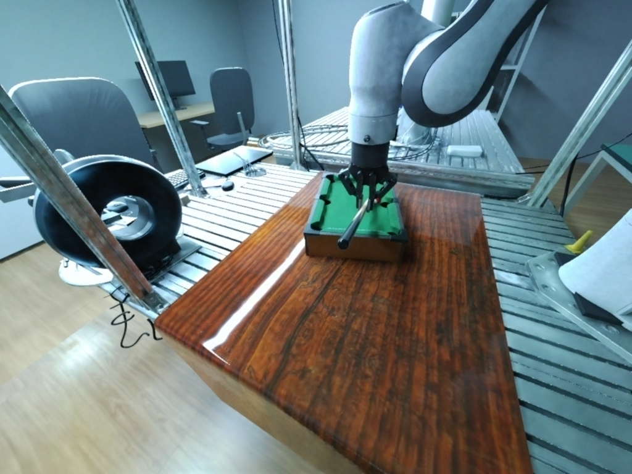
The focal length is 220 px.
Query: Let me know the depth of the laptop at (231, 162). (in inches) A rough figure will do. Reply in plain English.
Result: The z-distance from the camera to the laptop at (231, 162) is 43 inches.
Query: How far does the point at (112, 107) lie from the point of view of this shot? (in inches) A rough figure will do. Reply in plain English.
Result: The point at (112, 107) lies at roughly 46 inches from the camera.
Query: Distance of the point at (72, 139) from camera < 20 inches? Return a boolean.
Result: false
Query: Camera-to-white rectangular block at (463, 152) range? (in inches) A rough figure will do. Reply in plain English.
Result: From where the picture was taken, the white rectangular block at (463, 152) is about 34 inches away.
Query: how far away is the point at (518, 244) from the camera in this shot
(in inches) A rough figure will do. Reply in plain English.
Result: The point at (518, 244) sits 23 inches from the camera.
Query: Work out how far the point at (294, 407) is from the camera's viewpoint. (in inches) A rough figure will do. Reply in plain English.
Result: The depth of the point at (294, 407) is 13 inches.
